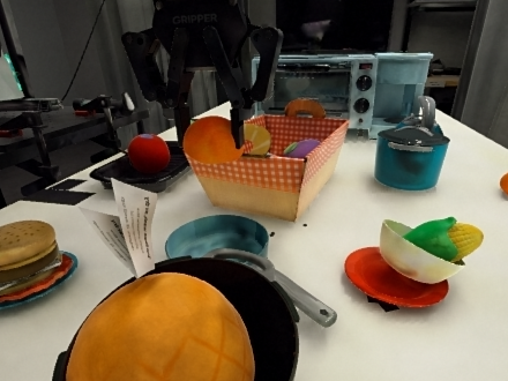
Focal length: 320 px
[request] What's the spatial distance between the toy hamburger at pixel (10, 260) and the cream bowl at pixel (421, 267), in cm? Round it. Leave out the unit.
[reply] 37
[request] Which one is more distant from the lens: the teal pot at pixel (394, 162) or the cream bowl at pixel (421, 267)?
[reply] teal pot
[request] Distance, the teal pot at pixel (394, 162) to the orange toy fruit at pixel (208, 148), in cm? Round it. Leave out the unit.
[reply] 36
[request] Can I get the width of the orange toy fruit at pixel (208, 148), in cm? Round it. Leave out the unit.
[reply] 5
